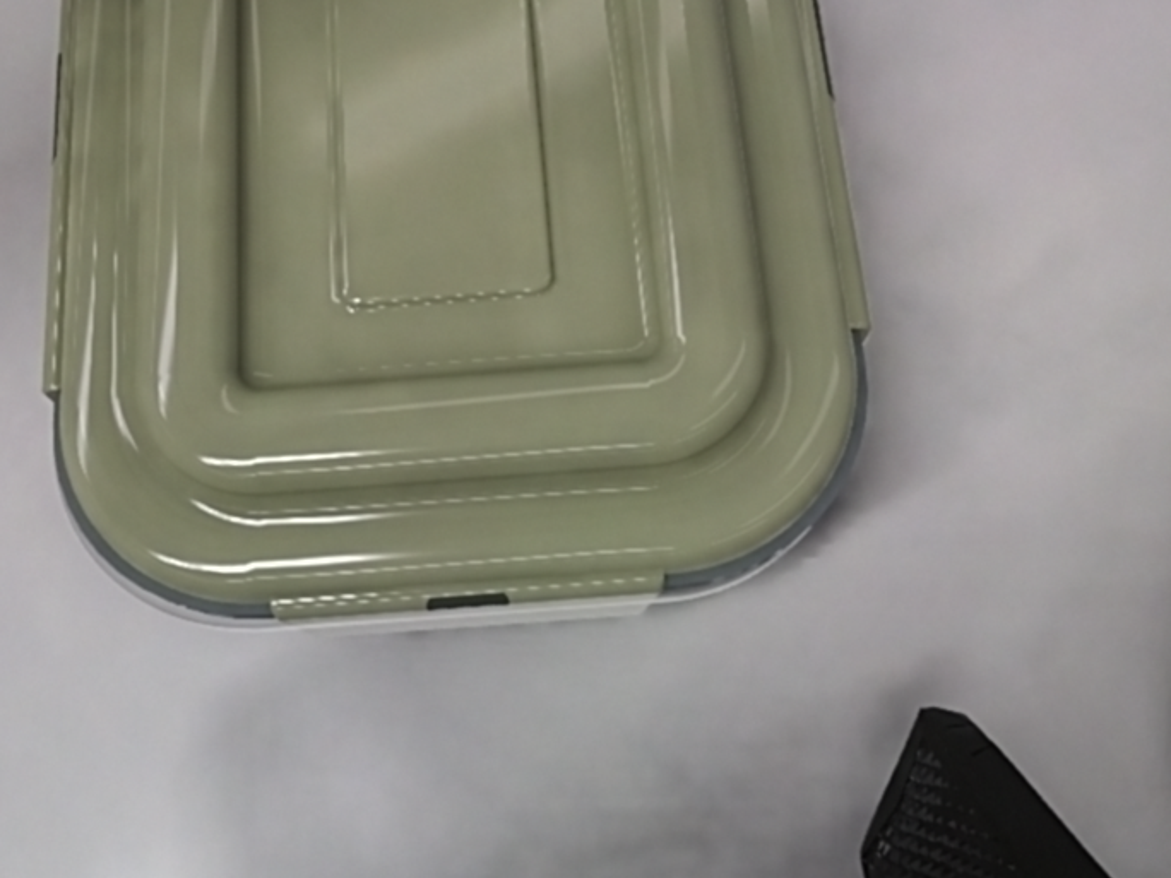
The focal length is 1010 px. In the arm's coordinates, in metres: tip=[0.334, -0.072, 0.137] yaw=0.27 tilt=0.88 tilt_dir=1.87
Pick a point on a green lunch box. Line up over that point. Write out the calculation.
Green lunch box: at (199, 618)
Where the gripper would land: (452, 762)
Error right in the image ≈ -0.026 m
Error up in the image ≈ 0.018 m
Image right, in the arm's axes = (cos(yaw), sin(yaw)) = (cos(0.27), sin(0.27)) = (0.964, 0.267)
Image up, in the arm's axes = (-sin(yaw), cos(yaw)) = (-0.267, 0.964)
Move = error right × image right + error up × image up = -0.026 × (0.964, 0.267) + 0.018 × (-0.267, 0.964) = (-0.030, 0.010) m
Target = tip + move = (0.334, -0.072) + (-0.030, 0.010) = (0.304, -0.062) m
Length of the move = √((-0.030)² + 0.010²) = 0.032 m
Lined up to begin with (within 0.02 m)? 0.032 ≥ 0.02, so no
